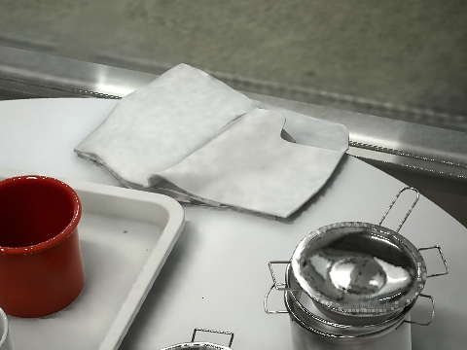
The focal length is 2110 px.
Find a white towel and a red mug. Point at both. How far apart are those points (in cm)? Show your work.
White towel: pixel (156, 134), depth ≈ 180.6 cm
Red mug: pixel (24, 282), depth ≈ 164.4 cm
Difference across the image ≈ 15.6 cm
Depth difference = 180.6 − 164.4 = 16.2 cm
Straight-line distance = √(difference across the image² + depth difference²) = √(15.6² + 16.2²) = 22.5 cm
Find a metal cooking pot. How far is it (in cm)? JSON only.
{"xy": [365, 320], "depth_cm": 153.6}
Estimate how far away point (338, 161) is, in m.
1.78
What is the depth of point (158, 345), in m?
1.65
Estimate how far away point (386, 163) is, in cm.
288.2
